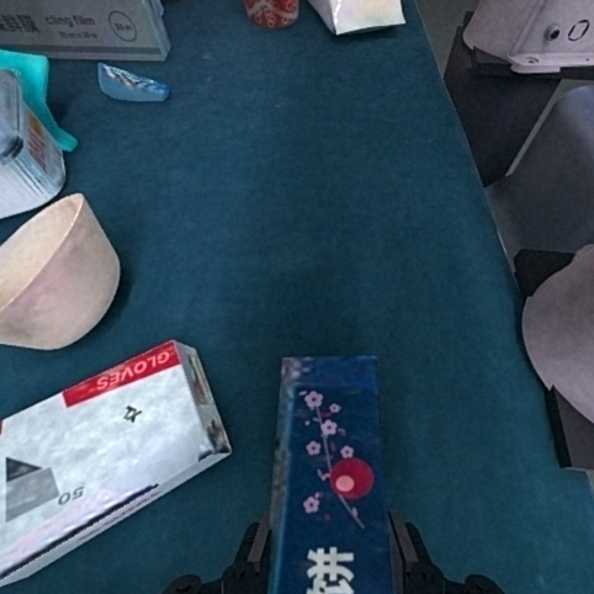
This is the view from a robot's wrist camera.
A straight line from the long box seen at <117, 24> to the beige bowl seen at <15, 307> would be 46.6cm long.
A straight line from the point at <374, 54> to the long white package seen at <345, 5> would be 7.7cm long.
Between the long box seen at <117, 24> and the beige bowl seen at <15, 307>, the one that comes first in depth is the beige bowl.
The Euclidean distance from the point at <215, 392> to the point at <268, 286> measures 9.5cm.
The z-distance from the camera to the long white package seen at <345, 5> is 45.7cm.
In camera coordinates, the point at <268, 286> has a depth of 27.5cm.
